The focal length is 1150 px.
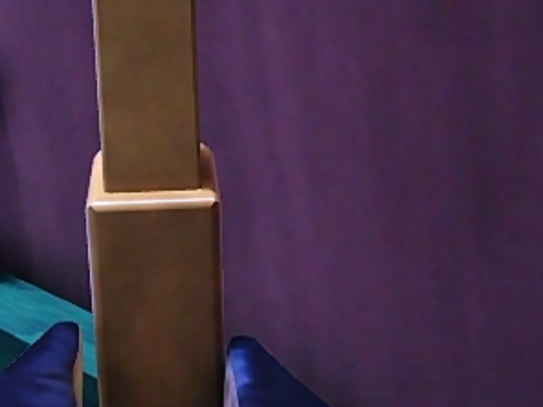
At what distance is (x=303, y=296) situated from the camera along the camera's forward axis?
0.142 metres

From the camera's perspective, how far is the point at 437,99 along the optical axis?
0.122m

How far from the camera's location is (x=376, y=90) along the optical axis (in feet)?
0.414

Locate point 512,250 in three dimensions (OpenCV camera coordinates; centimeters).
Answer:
(2.5, 0.5, 12.3)

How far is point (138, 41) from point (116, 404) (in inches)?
1.23

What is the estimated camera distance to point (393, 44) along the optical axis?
0.404 ft

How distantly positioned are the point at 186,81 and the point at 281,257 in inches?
2.15

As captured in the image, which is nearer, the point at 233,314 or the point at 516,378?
the point at 516,378

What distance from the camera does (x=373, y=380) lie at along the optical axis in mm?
140

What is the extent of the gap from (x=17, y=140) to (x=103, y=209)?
3.02 inches

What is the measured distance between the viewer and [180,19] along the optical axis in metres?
0.089

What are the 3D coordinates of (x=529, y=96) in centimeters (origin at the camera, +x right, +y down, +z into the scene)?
(2.5, -1.1, 11.6)

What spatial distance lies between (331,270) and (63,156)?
44mm

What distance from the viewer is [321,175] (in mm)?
134

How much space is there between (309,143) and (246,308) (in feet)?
0.086

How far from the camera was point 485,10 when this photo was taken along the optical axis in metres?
0.116

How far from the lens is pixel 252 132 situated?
0.138 meters

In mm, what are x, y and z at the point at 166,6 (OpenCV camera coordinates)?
(-8, -15, 88)

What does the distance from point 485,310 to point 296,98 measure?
0.032 metres

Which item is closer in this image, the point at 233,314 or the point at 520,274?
the point at 520,274
